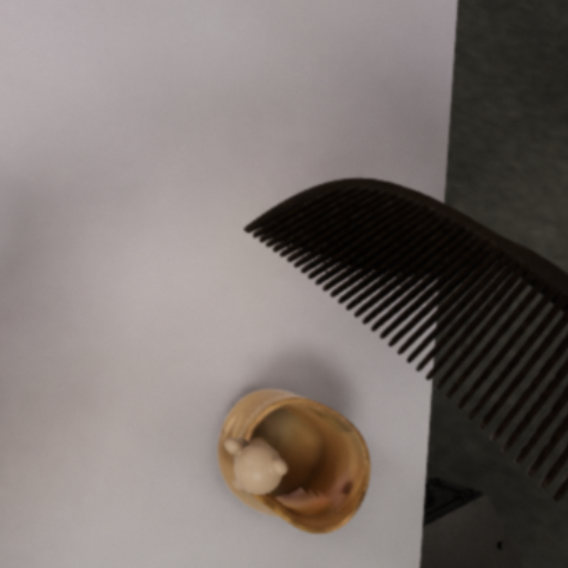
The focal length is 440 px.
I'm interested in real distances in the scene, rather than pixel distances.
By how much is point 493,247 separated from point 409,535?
27.5 centimetres

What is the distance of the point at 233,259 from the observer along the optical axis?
346mm

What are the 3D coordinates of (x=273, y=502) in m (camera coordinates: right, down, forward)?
(-0.006, 0.124, 0.243)

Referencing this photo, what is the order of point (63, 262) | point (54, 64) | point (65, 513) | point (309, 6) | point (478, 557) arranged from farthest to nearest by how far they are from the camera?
point (478, 557) → point (309, 6) → point (54, 64) → point (63, 262) → point (65, 513)

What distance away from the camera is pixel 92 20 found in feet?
1.242

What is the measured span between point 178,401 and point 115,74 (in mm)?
271

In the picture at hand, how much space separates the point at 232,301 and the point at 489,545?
1.559 ft

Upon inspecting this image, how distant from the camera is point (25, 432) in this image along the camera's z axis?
284 millimetres

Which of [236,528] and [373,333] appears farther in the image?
[373,333]

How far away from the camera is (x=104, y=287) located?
12.65 inches

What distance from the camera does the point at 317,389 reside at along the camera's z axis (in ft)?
1.086

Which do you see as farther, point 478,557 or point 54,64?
point 478,557

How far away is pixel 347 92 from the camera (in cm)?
40.5

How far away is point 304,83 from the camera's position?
0.399 meters

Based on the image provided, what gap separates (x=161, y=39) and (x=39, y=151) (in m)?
0.142

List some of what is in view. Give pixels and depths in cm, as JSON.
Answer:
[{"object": "dark brown comb", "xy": [359, 222], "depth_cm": 12.4}, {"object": "tan holder", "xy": [319, 493], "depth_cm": 28.0}]

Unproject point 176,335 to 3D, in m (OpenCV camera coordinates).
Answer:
(-0.081, 0.039, 0.322)

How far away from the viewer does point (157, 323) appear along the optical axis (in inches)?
12.66
